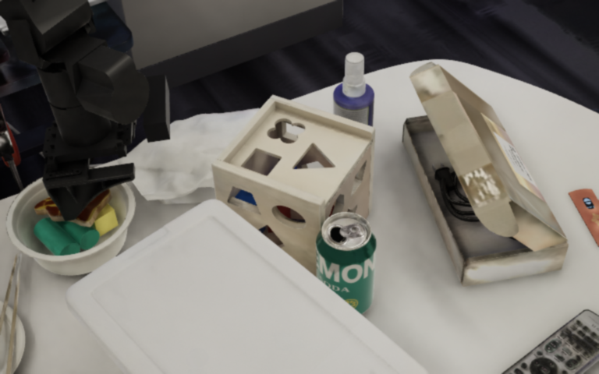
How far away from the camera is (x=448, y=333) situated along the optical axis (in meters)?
0.94

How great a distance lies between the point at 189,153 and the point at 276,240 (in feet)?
0.59

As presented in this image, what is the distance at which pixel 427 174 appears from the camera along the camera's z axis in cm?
109.0

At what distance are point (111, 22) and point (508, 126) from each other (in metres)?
0.57

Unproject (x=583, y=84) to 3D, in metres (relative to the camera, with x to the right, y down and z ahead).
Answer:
(0.828, -0.299, 2.437)

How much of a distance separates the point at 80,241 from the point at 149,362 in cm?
28.3

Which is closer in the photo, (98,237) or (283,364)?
(283,364)

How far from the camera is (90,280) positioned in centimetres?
85.5

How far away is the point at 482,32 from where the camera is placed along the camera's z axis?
2.64 meters

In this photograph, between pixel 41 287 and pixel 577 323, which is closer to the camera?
pixel 577 323

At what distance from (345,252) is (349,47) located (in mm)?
1800

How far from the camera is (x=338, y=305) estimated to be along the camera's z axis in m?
0.82

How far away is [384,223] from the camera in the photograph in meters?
1.06

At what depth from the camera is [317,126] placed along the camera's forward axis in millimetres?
999

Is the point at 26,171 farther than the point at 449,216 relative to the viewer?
Yes

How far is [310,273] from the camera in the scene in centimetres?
85.3

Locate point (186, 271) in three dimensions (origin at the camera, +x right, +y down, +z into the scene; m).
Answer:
(-0.116, 0.087, 0.862)
